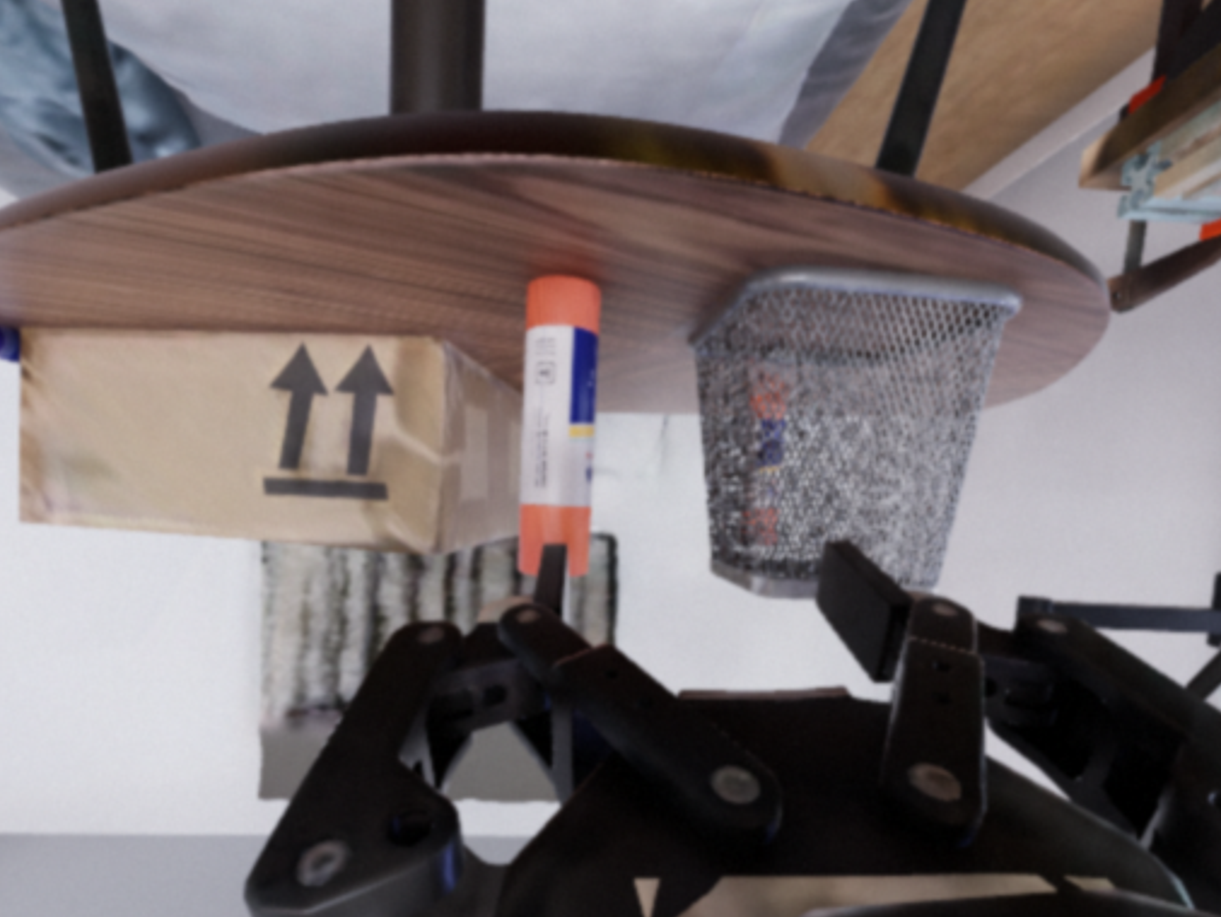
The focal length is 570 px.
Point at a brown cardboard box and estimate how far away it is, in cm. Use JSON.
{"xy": [437, 479], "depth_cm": 28.5}
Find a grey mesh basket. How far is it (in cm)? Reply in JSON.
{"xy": [811, 278], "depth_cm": 17.6}
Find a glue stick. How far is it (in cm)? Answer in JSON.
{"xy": [548, 365], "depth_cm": 19.7}
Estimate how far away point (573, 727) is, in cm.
9.5
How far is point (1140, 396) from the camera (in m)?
1.327
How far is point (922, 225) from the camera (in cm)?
15.0
